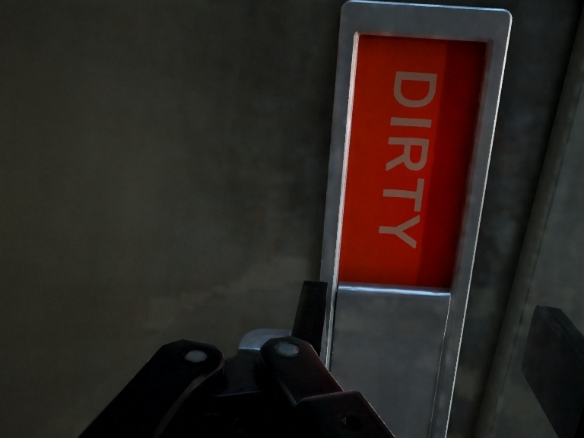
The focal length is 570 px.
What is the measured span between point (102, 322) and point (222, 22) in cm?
11.4

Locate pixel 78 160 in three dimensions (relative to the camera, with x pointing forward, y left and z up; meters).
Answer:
(0.191, 0.071, 0.020)

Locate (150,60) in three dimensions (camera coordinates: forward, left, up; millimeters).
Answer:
(179, 44, 50)

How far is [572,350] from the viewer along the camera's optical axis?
0.13 m

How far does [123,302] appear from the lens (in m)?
0.21

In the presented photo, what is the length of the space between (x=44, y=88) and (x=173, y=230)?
0.06m

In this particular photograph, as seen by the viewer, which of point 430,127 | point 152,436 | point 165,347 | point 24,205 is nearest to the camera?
point 152,436

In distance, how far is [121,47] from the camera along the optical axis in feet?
0.59

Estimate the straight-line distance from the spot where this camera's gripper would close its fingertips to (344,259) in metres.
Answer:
0.03

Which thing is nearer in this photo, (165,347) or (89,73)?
(165,347)

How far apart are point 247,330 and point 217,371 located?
0.311 feet

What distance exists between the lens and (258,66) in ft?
0.58

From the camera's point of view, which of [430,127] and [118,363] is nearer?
[430,127]

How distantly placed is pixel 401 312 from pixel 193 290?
0.239ft

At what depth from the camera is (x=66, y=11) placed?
0.581 ft

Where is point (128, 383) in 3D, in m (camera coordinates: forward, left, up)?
(0.104, 0.030, -0.030)

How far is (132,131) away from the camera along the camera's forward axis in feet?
0.61

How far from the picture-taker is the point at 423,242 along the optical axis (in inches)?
7.25

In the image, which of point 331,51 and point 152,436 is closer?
point 152,436

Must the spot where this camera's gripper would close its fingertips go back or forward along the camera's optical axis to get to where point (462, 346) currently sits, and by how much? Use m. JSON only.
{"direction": "forward", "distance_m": 0.036}

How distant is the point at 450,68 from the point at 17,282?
16.5cm

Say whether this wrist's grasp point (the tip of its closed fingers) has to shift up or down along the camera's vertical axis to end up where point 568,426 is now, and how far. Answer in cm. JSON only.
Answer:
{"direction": "down", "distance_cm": 1.9}

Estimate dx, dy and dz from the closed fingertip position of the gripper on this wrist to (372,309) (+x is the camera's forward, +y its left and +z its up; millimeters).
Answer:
(18, 13, 0)

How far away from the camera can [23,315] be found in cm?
21.0

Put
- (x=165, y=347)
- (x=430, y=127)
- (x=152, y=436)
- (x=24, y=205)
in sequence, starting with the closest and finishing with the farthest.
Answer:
(x=152, y=436) < (x=165, y=347) < (x=430, y=127) < (x=24, y=205)

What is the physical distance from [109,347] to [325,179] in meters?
0.10

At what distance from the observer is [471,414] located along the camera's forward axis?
0.21 meters
